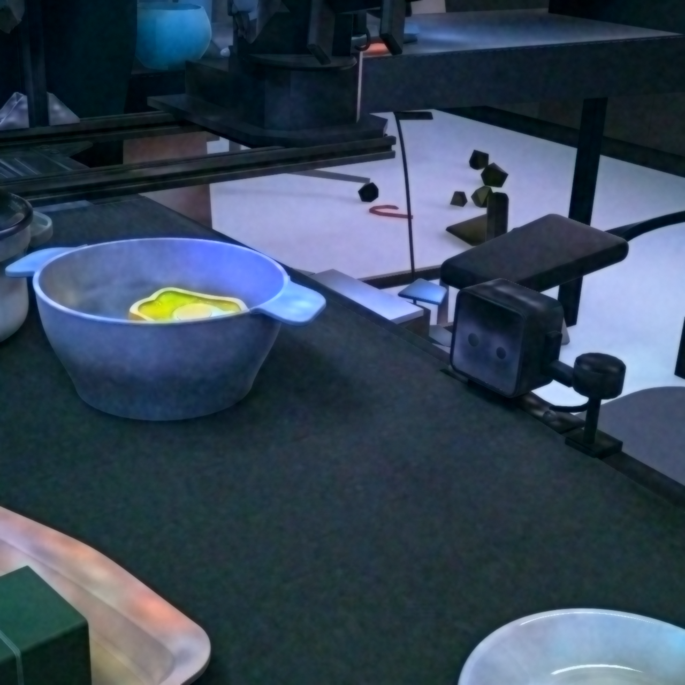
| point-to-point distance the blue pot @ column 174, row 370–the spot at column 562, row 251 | 71 centimeters |
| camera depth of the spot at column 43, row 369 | 54 centimeters |
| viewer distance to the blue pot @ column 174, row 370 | 47 centimeters |
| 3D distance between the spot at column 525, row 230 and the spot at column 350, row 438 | 73 centimeters |
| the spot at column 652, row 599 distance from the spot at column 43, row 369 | 31 centimeters |
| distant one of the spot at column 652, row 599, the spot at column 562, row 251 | The spot at column 562, row 251 |
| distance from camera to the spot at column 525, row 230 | 118 centimeters |
